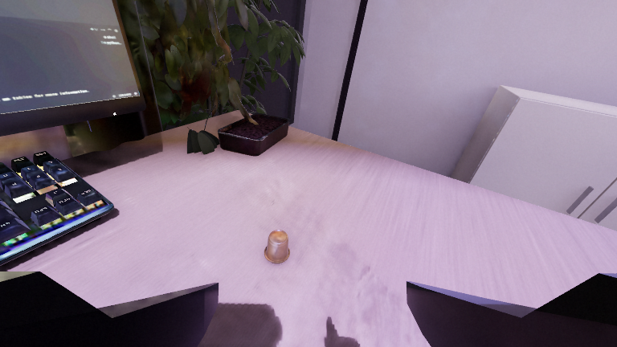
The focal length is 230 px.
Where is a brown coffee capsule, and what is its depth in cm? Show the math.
Location: (278, 247)
Opposite edges: (277, 229), (277, 263)
Size in pixels = 263 - 229 = 34 px
Actual size ≈ 3.8 cm
Distance from the camera = focal length × actual size / size in pixels = 230 × 3.8 / 34 = 25.7 cm
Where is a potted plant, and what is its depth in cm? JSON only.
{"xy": [234, 136], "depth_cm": 45.2}
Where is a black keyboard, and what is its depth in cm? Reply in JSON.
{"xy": [58, 211], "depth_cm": 25.6}
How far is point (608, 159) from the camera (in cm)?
93.6
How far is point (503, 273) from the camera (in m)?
0.30
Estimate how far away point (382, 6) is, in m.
1.45
